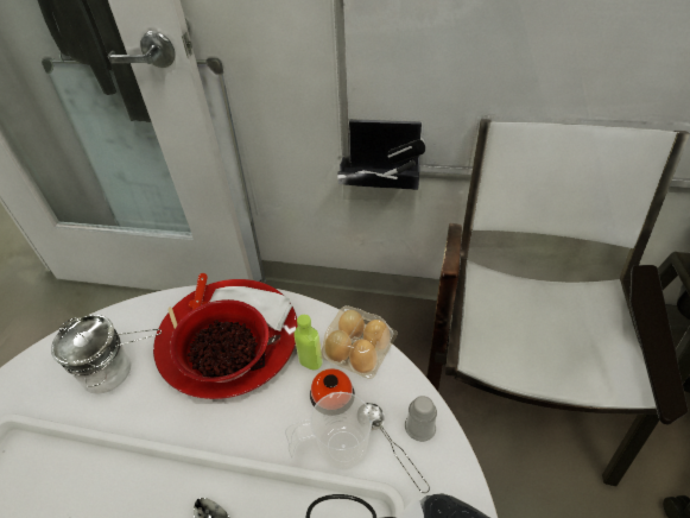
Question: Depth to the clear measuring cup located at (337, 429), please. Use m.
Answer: 0.724

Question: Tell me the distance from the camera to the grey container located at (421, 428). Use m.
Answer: 0.688

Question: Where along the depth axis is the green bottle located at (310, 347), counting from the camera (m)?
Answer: 0.751

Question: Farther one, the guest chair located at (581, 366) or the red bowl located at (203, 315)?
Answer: guest chair

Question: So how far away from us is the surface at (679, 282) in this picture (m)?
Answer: 1.601

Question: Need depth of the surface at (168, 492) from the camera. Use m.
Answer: 0.659

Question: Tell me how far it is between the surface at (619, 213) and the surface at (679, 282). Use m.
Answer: 0.494

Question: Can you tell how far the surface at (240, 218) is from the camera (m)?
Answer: 1.694

